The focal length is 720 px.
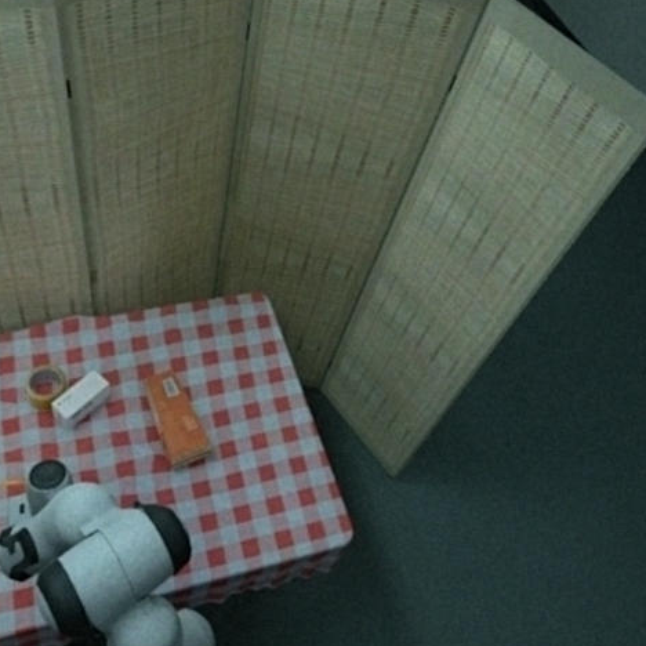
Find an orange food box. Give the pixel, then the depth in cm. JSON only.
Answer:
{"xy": [175, 424], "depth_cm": 179.6}

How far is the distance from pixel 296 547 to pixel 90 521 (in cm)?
82.3

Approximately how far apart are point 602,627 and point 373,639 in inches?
32.57

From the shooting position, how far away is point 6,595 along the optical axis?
5.068ft

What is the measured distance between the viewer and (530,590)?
2.626 meters

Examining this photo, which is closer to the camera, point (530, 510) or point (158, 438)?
point (158, 438)

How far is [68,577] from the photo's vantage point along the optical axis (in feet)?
3.060

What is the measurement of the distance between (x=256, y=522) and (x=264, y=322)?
23.46 inches

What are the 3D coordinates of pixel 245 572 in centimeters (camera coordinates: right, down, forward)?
(-18.4, 58.3, 169.8)

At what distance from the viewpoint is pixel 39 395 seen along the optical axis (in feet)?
5.781

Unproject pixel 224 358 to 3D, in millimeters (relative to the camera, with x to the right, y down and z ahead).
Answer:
(-278, 101, 2011)

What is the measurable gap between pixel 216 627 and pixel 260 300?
1056 millimetres

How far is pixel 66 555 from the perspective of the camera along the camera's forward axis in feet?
3.170

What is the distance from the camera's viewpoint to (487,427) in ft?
9.768

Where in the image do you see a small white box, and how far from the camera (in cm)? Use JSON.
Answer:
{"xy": [94, 391], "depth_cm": 179.6}

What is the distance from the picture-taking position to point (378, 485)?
107.12 inches

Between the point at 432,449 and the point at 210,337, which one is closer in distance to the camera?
the point at 210,337

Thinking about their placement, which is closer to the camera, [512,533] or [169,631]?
[169,631]

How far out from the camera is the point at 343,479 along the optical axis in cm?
270.0
